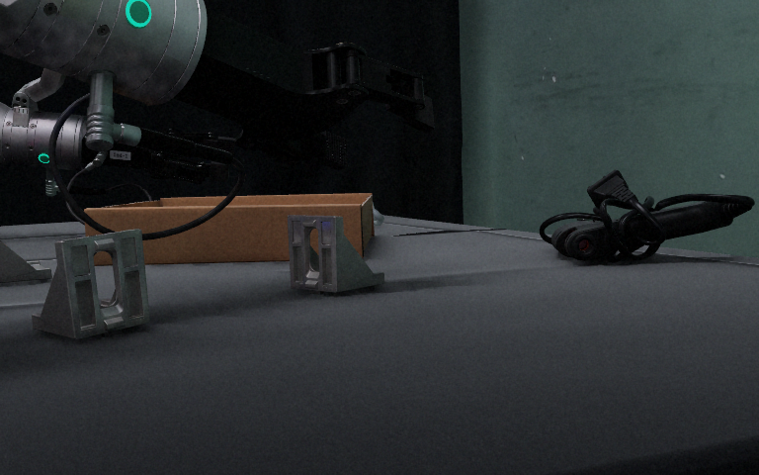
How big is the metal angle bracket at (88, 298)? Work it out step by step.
Real size ≈ 4.0 cm
Endpoints: (83, 236), (92, 335)
Size in the image = √((92 − 83)² + (335 − 236)²) = 99 px
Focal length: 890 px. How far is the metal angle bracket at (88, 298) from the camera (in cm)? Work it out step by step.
Distance from the camera = focal length × real size / size in the image = 890 × 4.0 / 99 = 36.0 cm
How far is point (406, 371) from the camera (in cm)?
28.2
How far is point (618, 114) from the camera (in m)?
1.162
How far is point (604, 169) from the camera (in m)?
1.195
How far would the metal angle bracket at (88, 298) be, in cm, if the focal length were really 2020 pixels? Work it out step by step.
Distance from the camera = focal length × real size / size in the image = 2020 × 4.0 / 99 = 81.6 cm
